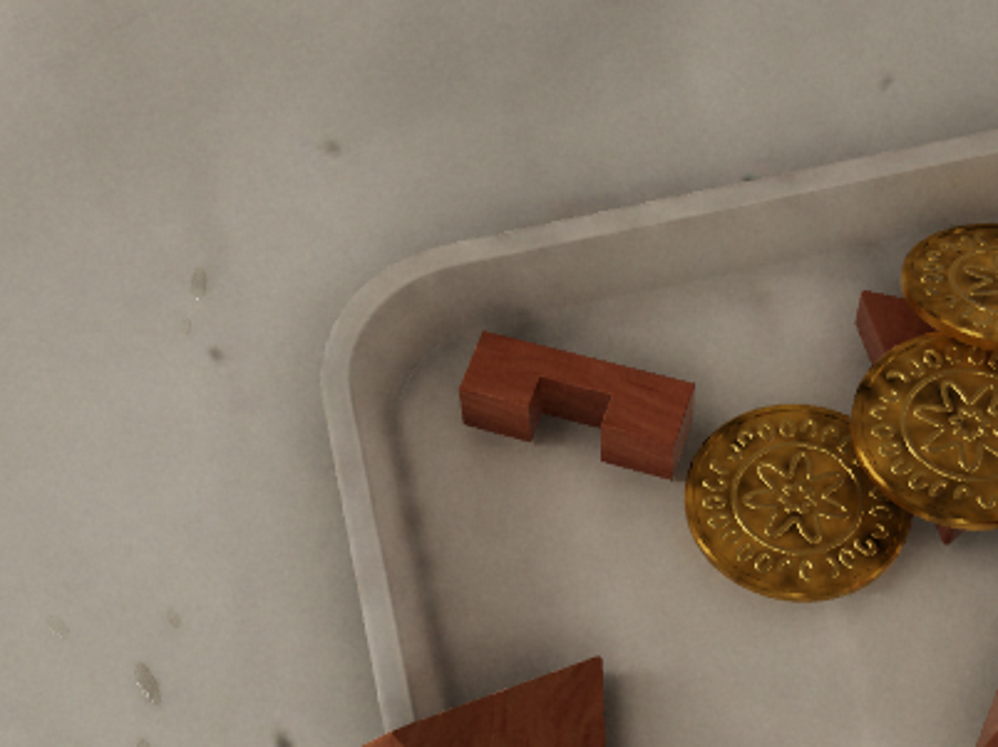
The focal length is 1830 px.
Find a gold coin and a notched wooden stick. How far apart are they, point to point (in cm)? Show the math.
Gold coin: at (964, 467), depth: about 27.7 cm
Notched wooden stick: at (626, 418), depth: about 29.1 cm
Gap across the image: about 4.9 cm
Depth gap = 29.1 - 27.7 = 1.4 cm
Total distance = sqrt(gap across the image^2 + depth gap^2) = sqrt(4.9^2 + 1.4^2) = 5.1 cm
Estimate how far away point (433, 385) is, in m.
0.314
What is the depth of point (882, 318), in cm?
29.6
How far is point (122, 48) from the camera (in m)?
0.370
